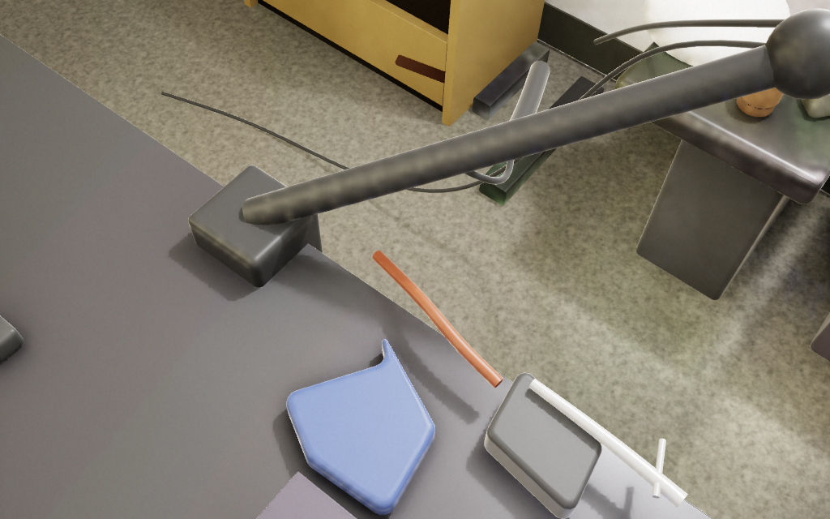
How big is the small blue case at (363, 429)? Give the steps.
True size ~ 10.1 cm
Opposite edges: (334, 378), (401, 496)
Size in pixels = sqrt((401 - 334)**2 + (496 - 378)**2) = 136 px
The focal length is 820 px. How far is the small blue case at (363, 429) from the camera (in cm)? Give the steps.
Distance from the camera = focal length * true size / size in pixels = 820 * 10.1 / 136 = 60.9 cm
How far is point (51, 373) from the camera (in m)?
0.641
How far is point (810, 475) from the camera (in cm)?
136.3
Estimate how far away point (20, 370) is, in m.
0.642
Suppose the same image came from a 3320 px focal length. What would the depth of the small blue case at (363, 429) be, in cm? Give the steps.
Distance from the camera = focal length * true size / size in pixels = 3320 * 10.1 / 136 = 246.6 cm
